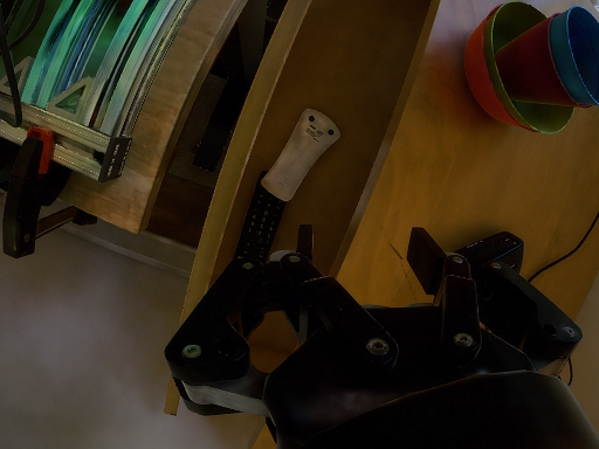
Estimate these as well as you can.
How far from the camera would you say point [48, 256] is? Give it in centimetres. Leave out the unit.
60.9
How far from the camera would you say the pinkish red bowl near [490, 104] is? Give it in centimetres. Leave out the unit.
20.6
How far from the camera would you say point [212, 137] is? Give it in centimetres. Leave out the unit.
80.5
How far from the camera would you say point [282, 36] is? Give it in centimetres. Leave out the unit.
24.1
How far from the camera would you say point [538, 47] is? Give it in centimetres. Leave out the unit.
14.0
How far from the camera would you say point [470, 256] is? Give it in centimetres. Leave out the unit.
25.0
